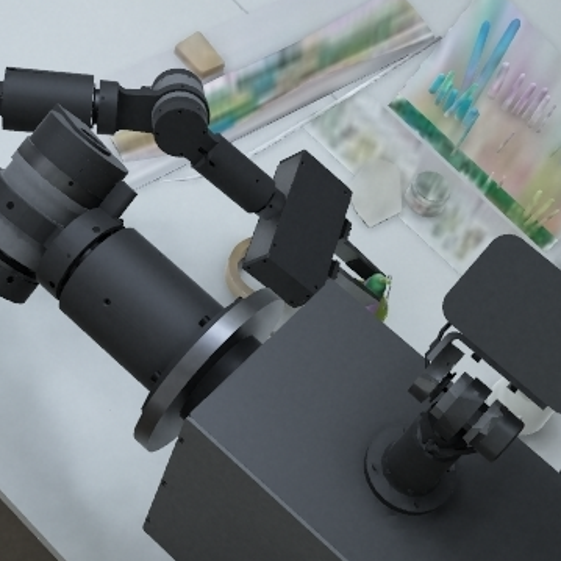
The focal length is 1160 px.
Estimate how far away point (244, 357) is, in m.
0.926
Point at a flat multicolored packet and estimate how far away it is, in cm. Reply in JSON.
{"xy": [539, 121], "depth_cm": 171.6}
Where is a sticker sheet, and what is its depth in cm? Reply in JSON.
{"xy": [350, 141], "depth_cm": 163.1}
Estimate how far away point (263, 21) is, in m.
1.710
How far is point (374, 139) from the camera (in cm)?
164.2
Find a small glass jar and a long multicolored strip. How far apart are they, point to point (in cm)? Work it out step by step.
Small glass jar: pixel (427, 202), depth ≈ 156.2 cm
Long multicolored strip: pixel (266, 41), depth ≈ 169.1 cm
Gap across the image ≈ 32.5 cm
Depth gap = 169.1 - 156.2 = 12.9 cm
Distance = √(gap across the image² + depth gap²) = √(32.5² + 12.9²) = 35.0 cm
